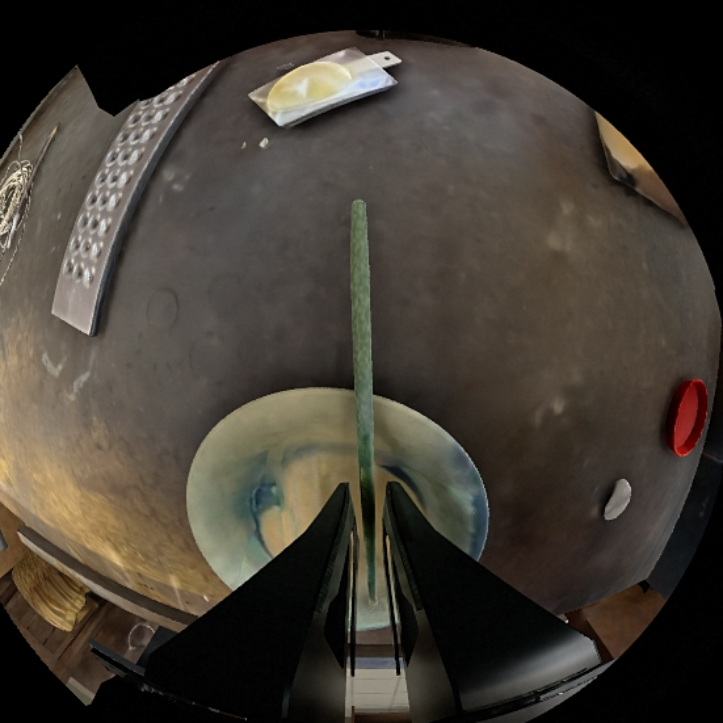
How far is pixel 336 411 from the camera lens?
0.093 meters

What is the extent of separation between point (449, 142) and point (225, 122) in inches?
4.20

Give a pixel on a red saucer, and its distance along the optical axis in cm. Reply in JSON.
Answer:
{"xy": [690, 402], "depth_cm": 11.0}

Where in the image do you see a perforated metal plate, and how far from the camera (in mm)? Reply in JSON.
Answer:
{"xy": [109, 198], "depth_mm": 101}

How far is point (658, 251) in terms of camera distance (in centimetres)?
10.5

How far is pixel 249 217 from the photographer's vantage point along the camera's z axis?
10.9 cm

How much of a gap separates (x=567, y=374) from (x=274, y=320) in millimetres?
128

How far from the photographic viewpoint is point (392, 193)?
10.7 centimetres

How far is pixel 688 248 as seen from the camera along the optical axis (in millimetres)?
103

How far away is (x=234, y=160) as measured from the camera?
10.6 centimetres

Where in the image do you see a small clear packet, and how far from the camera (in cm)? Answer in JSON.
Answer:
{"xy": [294, 87], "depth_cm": 9.1}

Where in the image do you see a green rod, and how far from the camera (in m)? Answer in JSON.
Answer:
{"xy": [361, 324], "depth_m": 0.082}

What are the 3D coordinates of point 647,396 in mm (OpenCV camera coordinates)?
(160, 17, 113)

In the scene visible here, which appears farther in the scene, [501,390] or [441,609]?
[501,390]

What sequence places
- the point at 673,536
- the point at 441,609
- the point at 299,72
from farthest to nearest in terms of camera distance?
the point at 673,536 > the point at 299,72 > the point at 441,609

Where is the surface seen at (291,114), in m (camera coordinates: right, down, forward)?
(-0.030, -0.105, 0.095)

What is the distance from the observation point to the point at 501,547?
122mm

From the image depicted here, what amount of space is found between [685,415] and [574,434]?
0.110 meters

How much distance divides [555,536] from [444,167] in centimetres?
19.4

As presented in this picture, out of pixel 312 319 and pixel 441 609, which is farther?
pixel 312 319

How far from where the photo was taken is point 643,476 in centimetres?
11.8
